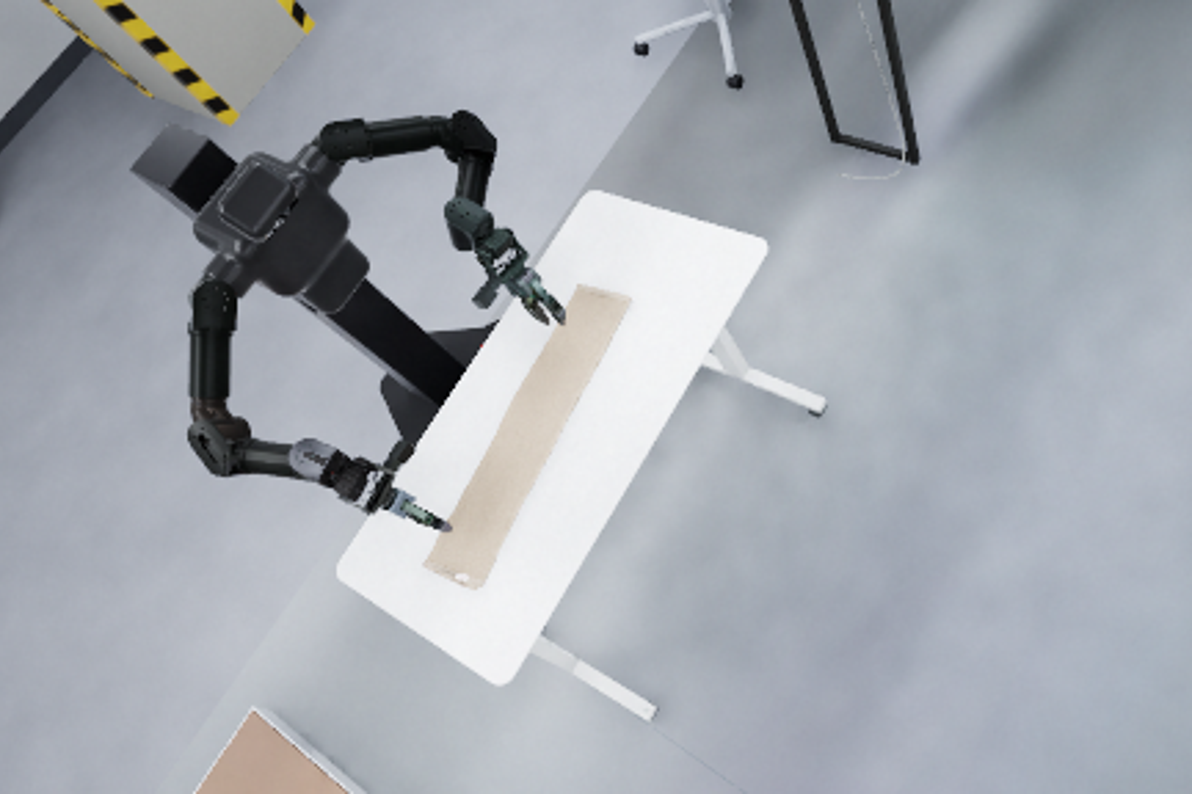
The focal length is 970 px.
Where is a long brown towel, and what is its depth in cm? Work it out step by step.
Position in the image: (511, 467)
Endpoints: (449, 580), (607, 289)
Span in pixels = sqrt((607 - 449)^2 + (580 - 289)^2) = 331 px
True span: about 79.6 cm
Depth = focal length * true span / span in pixels = 970 * 79.6 / 331 = 233.3 cm
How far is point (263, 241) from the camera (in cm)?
209.5
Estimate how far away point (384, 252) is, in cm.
397.6
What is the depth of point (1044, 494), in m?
2.652
